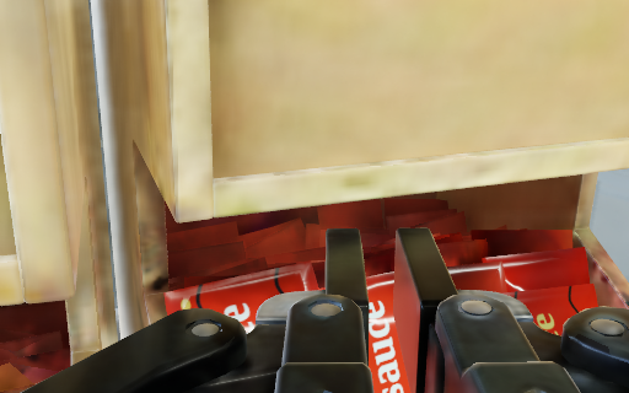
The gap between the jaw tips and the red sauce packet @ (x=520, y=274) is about 10.6 cm.
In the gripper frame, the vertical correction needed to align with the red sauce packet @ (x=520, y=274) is 3.8 cm down.
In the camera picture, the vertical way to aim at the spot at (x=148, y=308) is down.
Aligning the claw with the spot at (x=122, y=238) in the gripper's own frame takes 8.2 cm left and 3.0 cm down.
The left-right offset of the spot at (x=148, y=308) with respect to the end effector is 6.2 cm left.
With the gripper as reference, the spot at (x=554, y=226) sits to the right.
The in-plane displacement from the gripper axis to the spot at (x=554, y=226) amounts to 7.9 cm right and 3.2 cm down.
